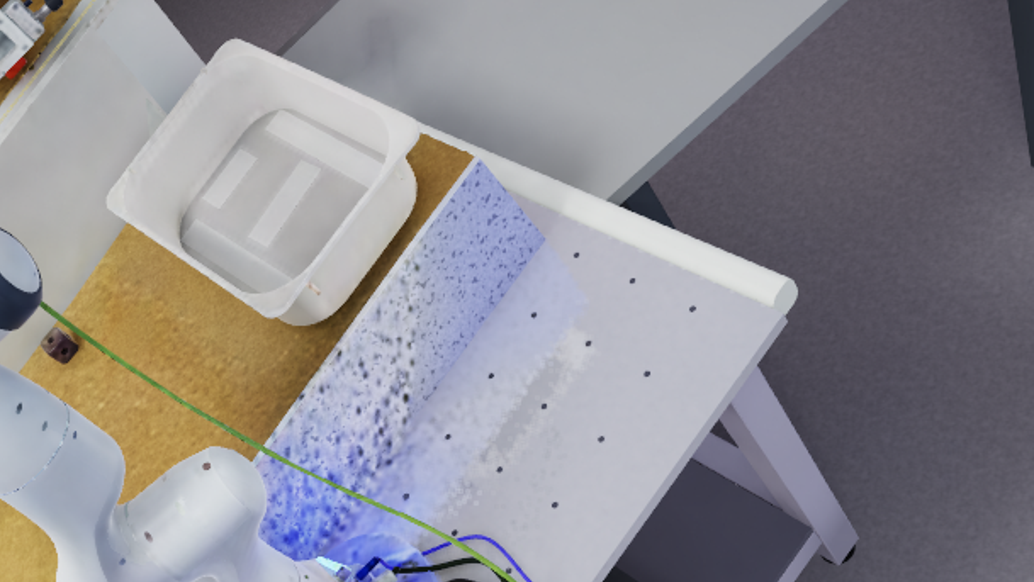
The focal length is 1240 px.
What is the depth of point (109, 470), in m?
1.195
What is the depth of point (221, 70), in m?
1.700
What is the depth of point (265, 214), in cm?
167.2
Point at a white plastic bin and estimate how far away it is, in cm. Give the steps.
Position in the image: (291, 153)
Edges: (209, 276), (340, 85)
Apparent size = √((340 − 209)² + (276 − 85)²) = 232 px
Actual size ≈ 31.6 cm
Depth = focal length × actual size / apparent size = 1240 × 31.6 / 232 = 168.9 cm
